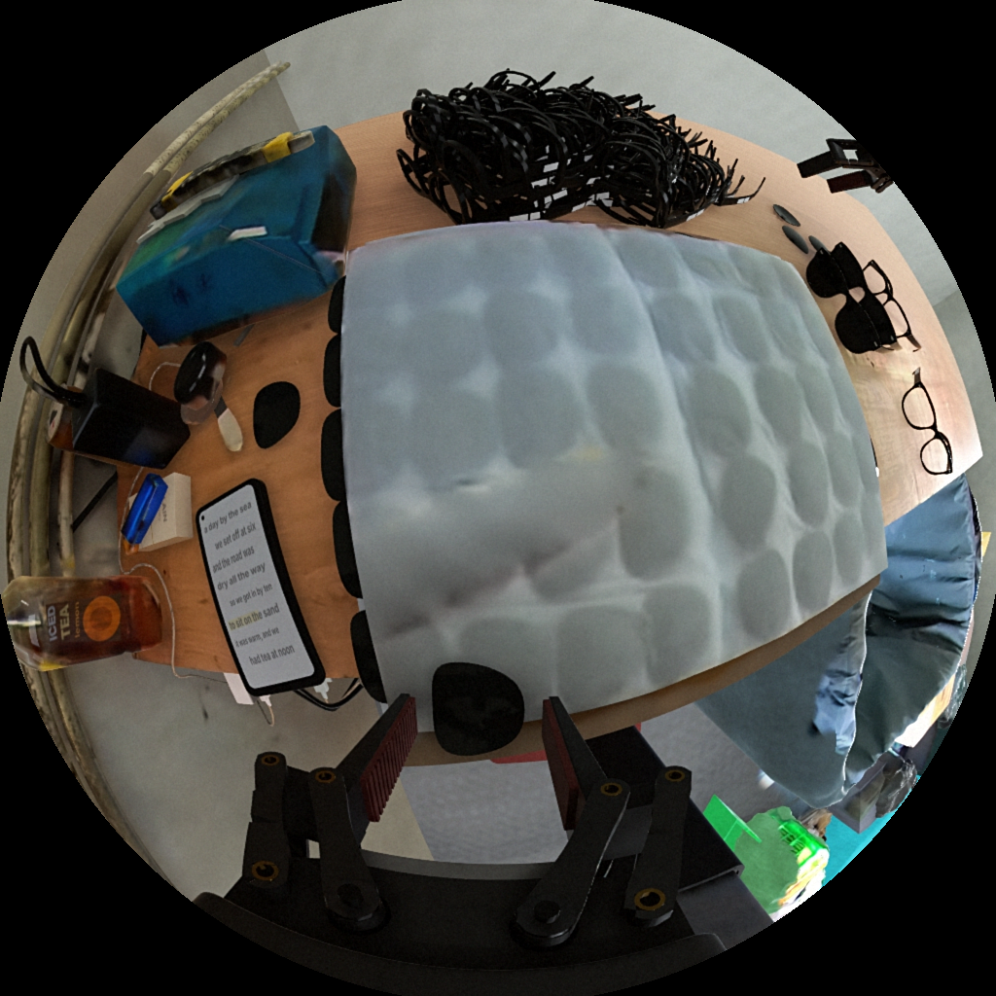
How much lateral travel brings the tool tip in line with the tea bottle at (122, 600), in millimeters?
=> 316 mm to the left
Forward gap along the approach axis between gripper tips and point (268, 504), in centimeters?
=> 6.2 cm
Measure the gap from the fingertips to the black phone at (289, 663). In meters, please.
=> 0.156 m
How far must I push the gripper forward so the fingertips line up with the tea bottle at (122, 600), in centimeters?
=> 1.5 cm
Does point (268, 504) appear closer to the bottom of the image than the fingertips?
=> No
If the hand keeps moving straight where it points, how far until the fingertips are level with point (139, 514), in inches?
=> 1.2 in
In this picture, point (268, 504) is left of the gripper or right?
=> Left
